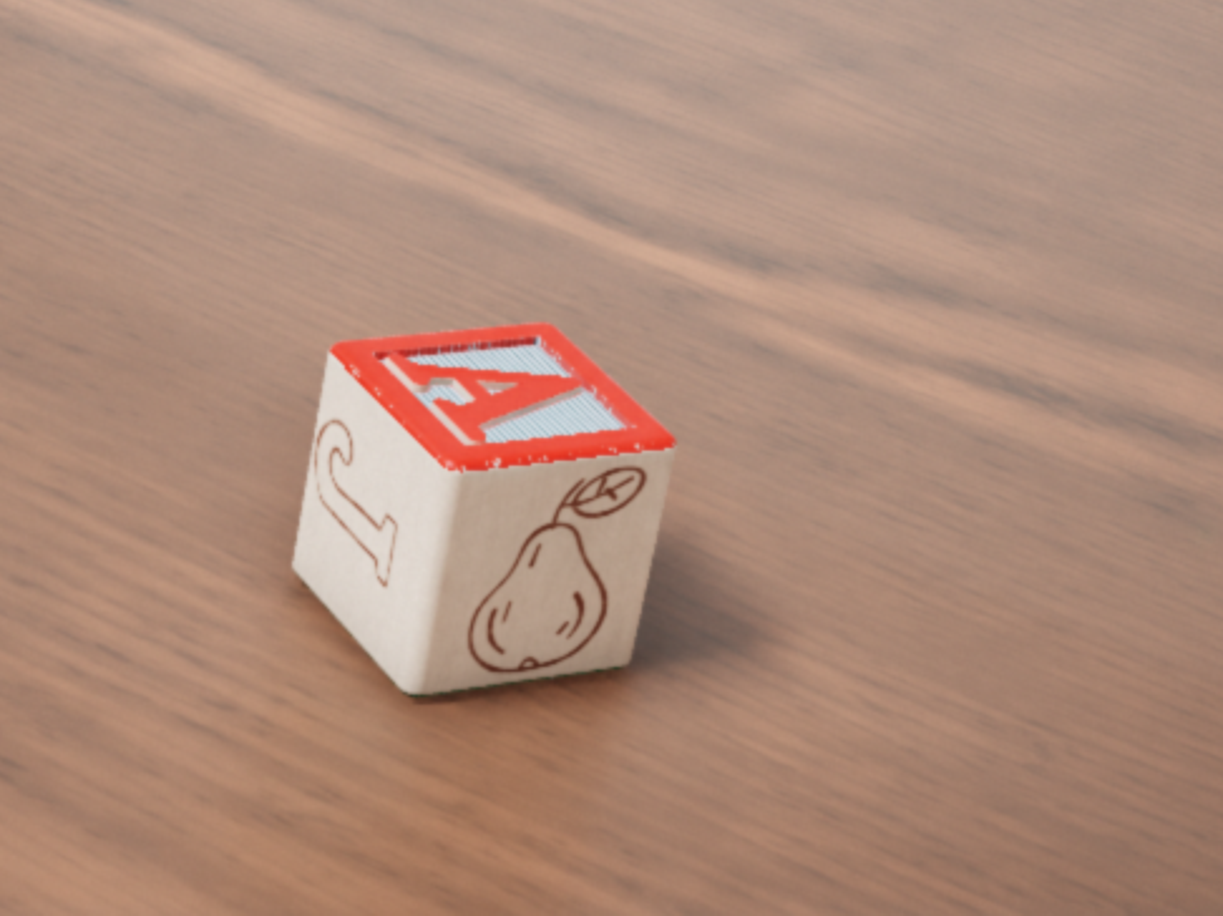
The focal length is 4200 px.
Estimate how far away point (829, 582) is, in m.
0.51
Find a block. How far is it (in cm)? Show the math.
Position in the image: (449, 557)
Edges: (307, 480), (656, 539)
Span in the image = sqrt((656 - 307)**2 + (539 - 480)**2) = 354 px
True span ~ 4.1 cm
Distance = focal length * true span / span in the image = 4200 * 4.1 / 354 = 48.6 cm
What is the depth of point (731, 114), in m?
0.64
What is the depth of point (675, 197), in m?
0.61
